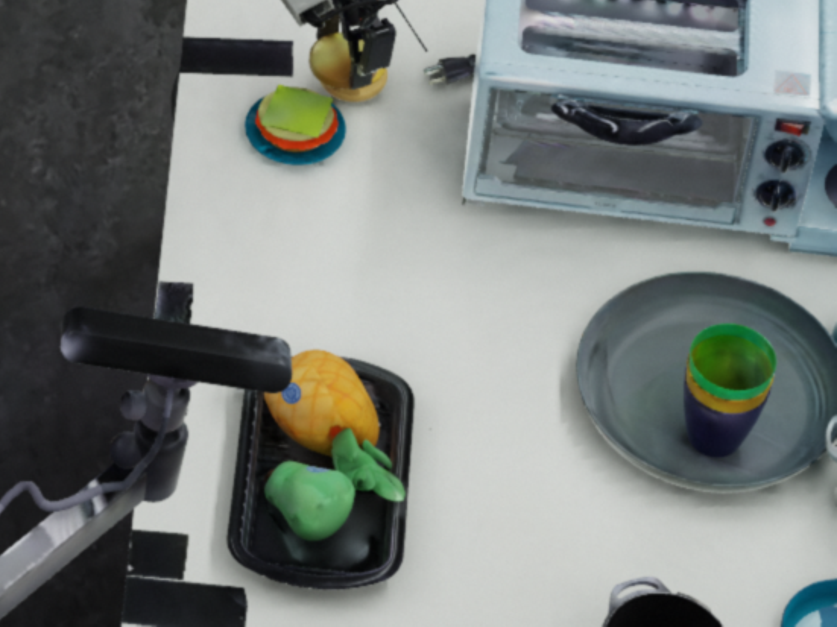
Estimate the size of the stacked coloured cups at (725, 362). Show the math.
Actual span: about 7.6 cm
Edge pixels: (690, 362), (775, 362)
Span in the image = 775 - 690 = 85 px
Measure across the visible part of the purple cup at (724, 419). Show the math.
Actual span: about 6.3 cm
Edge pixels: (683, 408), (753, 427)
Span in the image = sqrt((753 - 683)^2 + (427 - 408)^2) = 73 px
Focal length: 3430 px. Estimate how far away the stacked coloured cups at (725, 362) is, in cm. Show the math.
Distance from the camera = focal length * actual span / span in the image = 3430 * 7.6 / 85 = 306.7 cm
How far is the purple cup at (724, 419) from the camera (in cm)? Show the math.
Distance from the camera = focal length * actual span / span in the image = 3430 * 6.3 / 73 = 296.0 cm
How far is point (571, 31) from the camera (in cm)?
322.0
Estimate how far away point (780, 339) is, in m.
3.19
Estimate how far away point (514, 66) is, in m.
3.15
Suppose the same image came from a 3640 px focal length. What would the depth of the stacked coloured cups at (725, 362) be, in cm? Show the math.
Distance from the camera = focal length * actual span / span in the image = 3640 * 7.6 / 85 = 325.5 cm
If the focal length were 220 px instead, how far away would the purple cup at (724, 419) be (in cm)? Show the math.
Distance from the camera = focal length * actual span / span in the image = 220 * 6.3 / 73 = 19.0 cm
